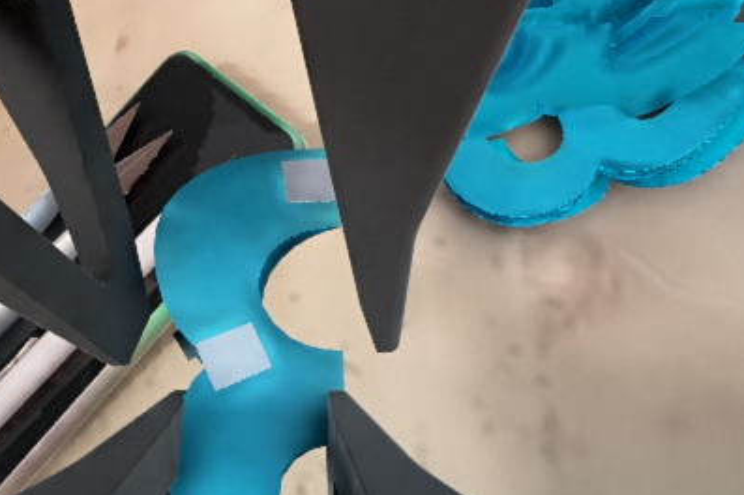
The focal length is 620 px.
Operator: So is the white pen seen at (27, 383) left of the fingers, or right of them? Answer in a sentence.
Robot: Compared with the jaws, the white pen seen at (27, 383) is off to the left.
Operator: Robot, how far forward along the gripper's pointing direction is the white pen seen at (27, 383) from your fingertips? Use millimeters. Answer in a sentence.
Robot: For the fingertips to be even with the white pen seen at (27, 383), the arm must advance 85 mm.
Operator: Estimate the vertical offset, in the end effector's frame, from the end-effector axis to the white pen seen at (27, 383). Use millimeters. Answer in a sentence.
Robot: The gripper's vertical error to the white pen seen at (27, 383), expressed in its own frame, is 52 mm down.
